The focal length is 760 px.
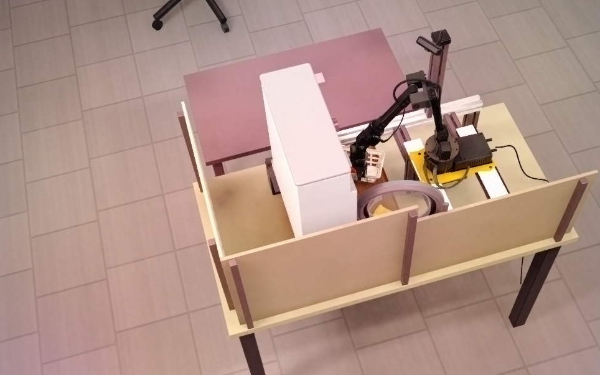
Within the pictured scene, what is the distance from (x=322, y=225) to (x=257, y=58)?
3.536 ft

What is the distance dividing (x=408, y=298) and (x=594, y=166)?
1.085 metres

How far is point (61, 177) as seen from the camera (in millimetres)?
3565

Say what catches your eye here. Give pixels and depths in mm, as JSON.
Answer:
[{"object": "white basket", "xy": [371, 177], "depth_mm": 2353}, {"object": "washing machine", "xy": [327, 178], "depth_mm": 1857}]

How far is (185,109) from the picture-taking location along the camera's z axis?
225.2 centimetres

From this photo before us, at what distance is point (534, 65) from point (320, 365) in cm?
187.5

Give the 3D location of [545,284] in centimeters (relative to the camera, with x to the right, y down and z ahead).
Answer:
(101.1, 39.9, 312.6)

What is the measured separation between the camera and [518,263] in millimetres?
3186

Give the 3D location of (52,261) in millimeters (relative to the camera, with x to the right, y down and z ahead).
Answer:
(-1076, 323, 3317)

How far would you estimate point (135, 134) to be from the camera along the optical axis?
367.9 cm

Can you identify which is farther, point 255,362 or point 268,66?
point 268,66

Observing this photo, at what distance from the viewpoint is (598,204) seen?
332.1 cm

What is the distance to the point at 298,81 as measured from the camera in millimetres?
2027

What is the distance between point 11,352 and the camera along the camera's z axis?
3096 millimetres

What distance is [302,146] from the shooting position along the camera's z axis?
6.265ft

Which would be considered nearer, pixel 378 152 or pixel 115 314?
pixel 378 152

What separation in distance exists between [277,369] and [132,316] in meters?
0.654

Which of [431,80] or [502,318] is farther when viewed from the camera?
[502,318]
